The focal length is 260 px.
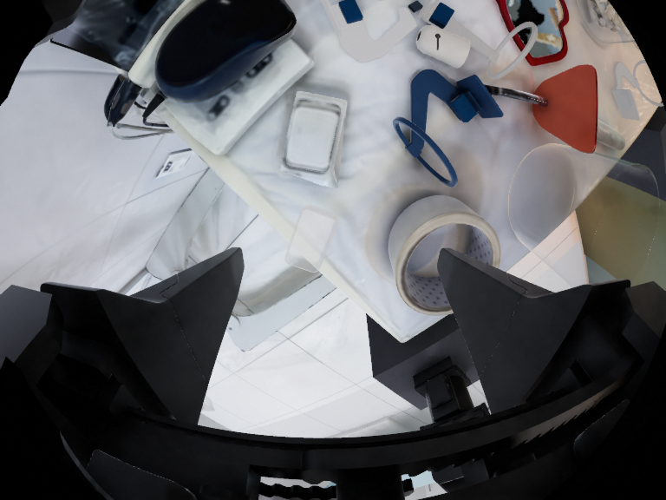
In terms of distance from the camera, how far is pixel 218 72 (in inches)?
5.21

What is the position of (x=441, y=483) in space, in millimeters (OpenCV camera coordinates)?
(105, 225, 168)

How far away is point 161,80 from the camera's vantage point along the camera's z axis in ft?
0.43

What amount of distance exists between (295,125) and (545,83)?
0.22m

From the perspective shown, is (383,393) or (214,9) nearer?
(214,9)

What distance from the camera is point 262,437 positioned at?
0.04 metres

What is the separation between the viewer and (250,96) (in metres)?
0.17

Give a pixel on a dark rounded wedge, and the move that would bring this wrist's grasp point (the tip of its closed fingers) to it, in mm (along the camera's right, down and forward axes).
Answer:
(200, 71), offset (-90, -120, 17)

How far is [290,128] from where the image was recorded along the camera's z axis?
0.581ft

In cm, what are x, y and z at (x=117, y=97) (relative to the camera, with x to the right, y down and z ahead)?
(-17.7, -12.5, 14.0)

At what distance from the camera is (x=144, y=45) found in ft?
0.41

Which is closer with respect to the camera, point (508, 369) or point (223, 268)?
point (508, 369)

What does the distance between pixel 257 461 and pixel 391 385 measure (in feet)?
1.15

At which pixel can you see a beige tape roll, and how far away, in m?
(404, 229), 0.196 m

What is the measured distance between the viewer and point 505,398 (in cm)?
6.3

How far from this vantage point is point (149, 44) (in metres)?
0.12

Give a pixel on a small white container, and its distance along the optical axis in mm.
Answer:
(325, 113), 169 mm

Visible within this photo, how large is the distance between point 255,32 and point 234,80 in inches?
1.67

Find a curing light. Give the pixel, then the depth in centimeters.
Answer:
[562, 116], 13.2 centimeters

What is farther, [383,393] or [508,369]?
[383,393]

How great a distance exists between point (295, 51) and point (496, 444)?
0.710 feet

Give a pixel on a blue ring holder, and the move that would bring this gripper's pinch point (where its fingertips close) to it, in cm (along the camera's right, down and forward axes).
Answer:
[480, 98], offset (10.9, -12.0, 4.5)
